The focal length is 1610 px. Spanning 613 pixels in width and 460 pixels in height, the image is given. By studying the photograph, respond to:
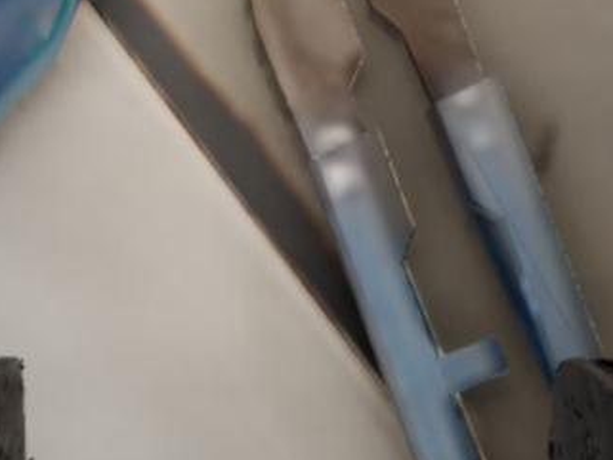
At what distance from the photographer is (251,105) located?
17.7 centimetres

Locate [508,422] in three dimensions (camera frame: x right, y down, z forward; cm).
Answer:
(2.2, 2.1, 17.4)

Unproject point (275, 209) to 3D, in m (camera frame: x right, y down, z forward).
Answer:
(-0.003, -0.002, 0.176)

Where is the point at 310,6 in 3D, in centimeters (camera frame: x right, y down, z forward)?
(0.0, -2.4, 17.3)

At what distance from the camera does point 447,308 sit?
17.5 centimetres

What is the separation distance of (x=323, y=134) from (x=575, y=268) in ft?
0.10

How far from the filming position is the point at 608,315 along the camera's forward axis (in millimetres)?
176

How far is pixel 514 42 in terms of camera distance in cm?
18.0

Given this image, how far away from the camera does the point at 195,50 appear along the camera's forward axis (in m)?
0.18

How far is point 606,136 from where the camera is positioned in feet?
0.59

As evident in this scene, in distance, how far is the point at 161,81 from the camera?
0.18m

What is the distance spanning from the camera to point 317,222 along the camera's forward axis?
17.6 cm

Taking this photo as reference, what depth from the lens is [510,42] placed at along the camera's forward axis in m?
0.18
